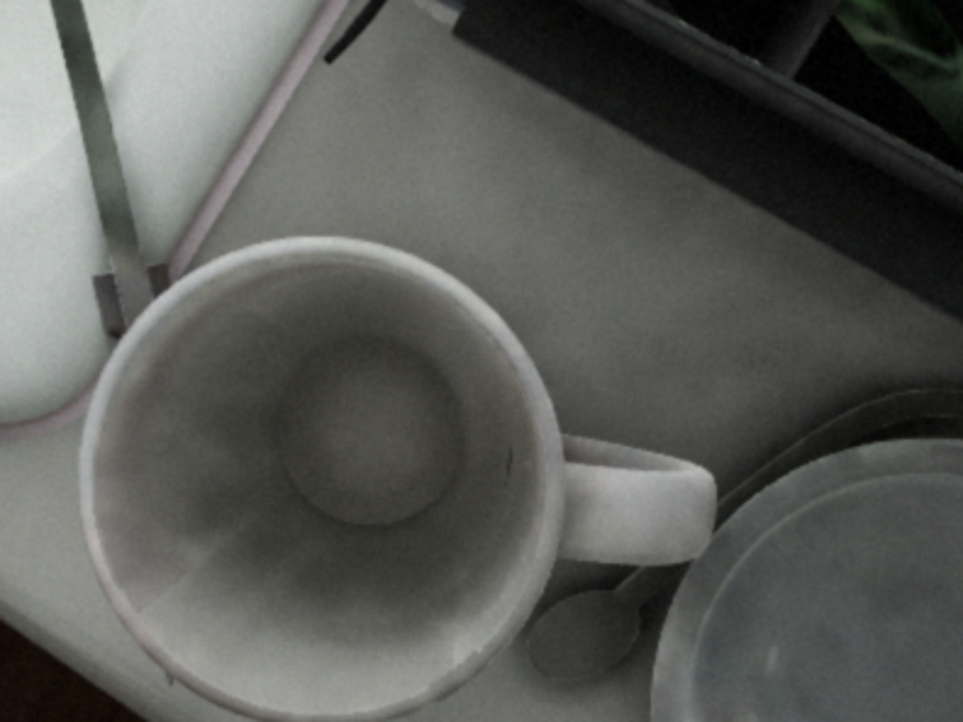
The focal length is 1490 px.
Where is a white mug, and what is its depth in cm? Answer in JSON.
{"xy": [408, 501], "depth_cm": 42.2}
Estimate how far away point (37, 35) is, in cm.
64.4
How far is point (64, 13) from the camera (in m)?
0.431
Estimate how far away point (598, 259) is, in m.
0.427
